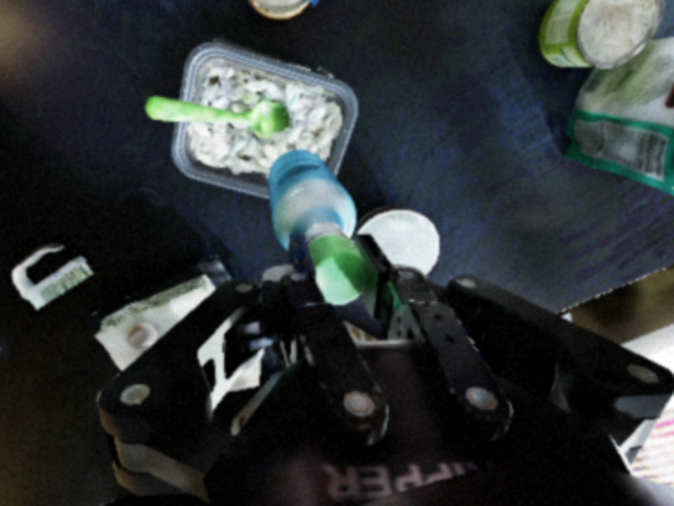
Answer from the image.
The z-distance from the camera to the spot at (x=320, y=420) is eight centimetres.
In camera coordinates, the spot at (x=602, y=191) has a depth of fifty-eight centimetres.
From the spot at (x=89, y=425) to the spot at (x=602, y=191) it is ninety centimetres.
